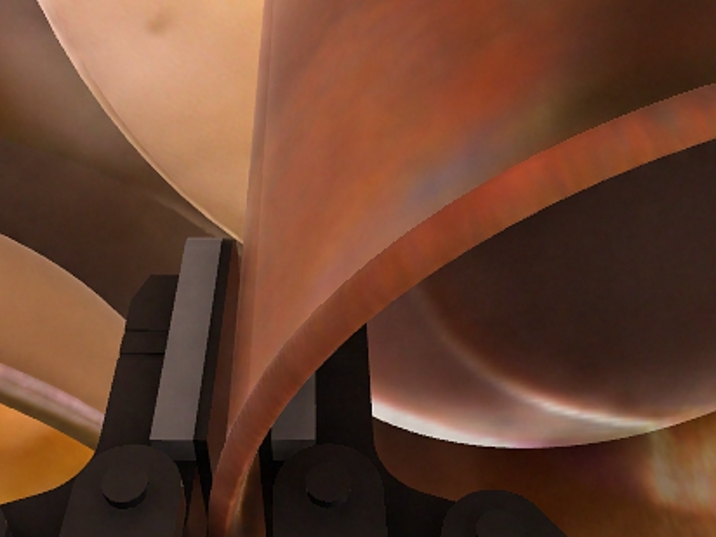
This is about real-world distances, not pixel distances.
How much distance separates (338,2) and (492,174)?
0.056 meters

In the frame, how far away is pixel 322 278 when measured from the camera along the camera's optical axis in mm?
94

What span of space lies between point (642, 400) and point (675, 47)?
0.116m

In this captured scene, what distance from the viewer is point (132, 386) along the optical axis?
0.123 m

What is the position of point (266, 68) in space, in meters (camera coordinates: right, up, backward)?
(-0.014, 0.031, -0.152)

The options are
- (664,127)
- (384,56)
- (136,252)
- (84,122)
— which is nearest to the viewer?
(664,127)

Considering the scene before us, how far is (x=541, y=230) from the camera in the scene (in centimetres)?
15.3

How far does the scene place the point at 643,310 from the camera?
16.9 centimetres

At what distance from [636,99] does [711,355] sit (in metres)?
0.112

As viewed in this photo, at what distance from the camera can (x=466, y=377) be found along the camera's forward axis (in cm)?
17.7

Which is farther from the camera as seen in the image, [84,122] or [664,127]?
[84,122]

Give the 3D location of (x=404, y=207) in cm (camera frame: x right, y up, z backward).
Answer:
(0.4, 0.5, -8.8)

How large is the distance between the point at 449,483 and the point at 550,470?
2.2cm

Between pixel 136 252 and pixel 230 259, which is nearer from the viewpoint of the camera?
pixel 230 259

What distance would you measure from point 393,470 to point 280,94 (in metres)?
0.075

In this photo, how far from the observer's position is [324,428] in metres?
0.119

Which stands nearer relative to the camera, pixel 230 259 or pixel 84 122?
pixel 230 259

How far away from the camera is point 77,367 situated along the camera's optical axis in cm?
37.2

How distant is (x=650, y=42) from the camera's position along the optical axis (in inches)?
3.34

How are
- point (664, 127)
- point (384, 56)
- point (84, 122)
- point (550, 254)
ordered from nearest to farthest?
point (664, 127)
point (384, 56)
point (550, 254)
point (84, 122)

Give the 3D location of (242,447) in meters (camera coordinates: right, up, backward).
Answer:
(-0.011, -0.018, -0.097)

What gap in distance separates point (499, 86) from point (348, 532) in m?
0.048

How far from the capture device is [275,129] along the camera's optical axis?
130 mm
